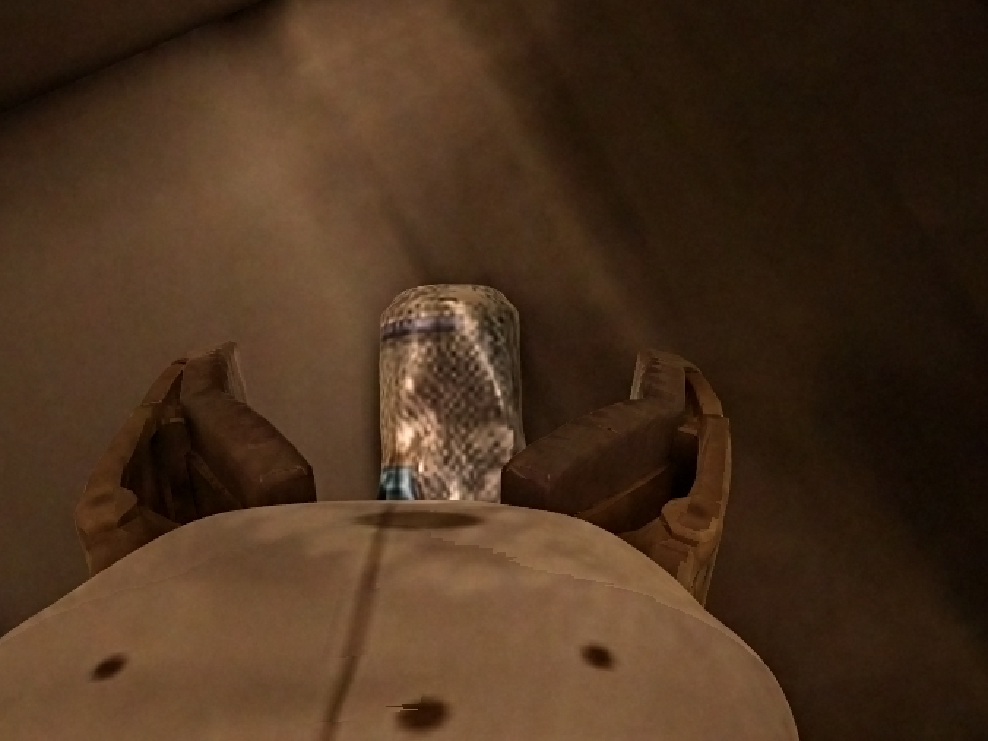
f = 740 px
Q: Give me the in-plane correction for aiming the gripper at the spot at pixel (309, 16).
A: Left by 6.4 cm; up by 9.9 cm
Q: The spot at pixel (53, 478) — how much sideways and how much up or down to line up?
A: Left by 14.1 cm; down by 5.6 cm
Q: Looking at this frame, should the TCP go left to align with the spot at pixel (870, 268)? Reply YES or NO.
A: NO
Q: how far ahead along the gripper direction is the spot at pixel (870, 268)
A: 14.6 cm
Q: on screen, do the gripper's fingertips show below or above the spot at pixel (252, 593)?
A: Above
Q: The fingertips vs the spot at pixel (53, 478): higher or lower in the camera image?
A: Higher
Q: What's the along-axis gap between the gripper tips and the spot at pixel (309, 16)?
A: 15.9 cm
